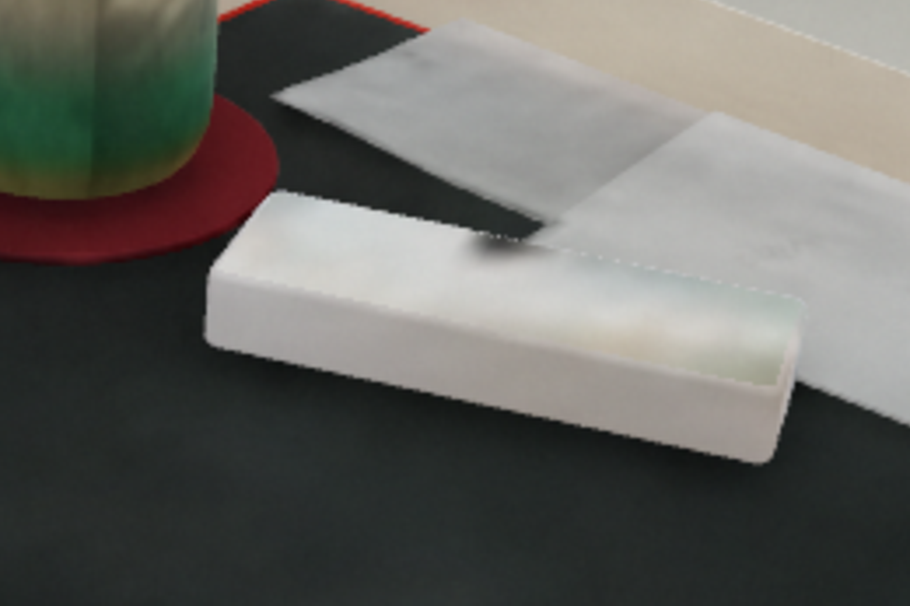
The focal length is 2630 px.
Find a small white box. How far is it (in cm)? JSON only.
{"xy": [523, 338], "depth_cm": 45.8}
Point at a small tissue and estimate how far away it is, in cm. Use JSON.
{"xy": [579, 141], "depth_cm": 56.4}
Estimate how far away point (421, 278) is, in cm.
47.3
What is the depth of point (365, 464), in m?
0.44
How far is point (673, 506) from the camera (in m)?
0.44
